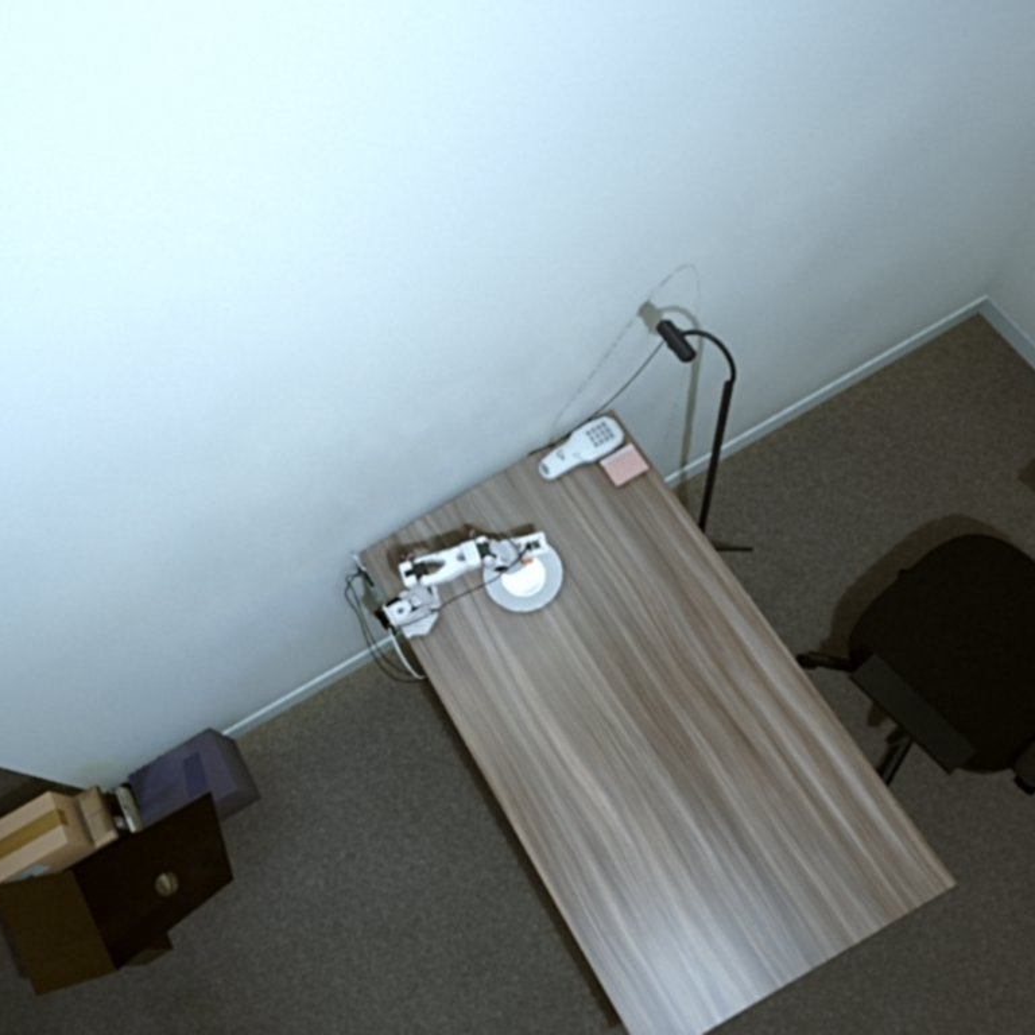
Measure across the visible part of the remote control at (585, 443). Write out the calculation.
Real size ≈ 20.7 cm
Edges: (539, 467), (619, 427)
Size in pixels = √((619 − 539)² + (467 − 427)²) = 89 px
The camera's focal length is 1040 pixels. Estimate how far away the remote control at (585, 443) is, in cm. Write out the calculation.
Depth = focal length × real size / size in pixels = 1040 × 20.7 / 89 = 241.9 cm
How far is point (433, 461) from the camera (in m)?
2.256
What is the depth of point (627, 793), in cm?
212.4
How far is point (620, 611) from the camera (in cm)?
226.3
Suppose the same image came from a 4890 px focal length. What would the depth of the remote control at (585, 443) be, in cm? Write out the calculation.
Depth = focal length × real size / size in pixels = 4890 × 20.7 / 89 = 1137.3 cm
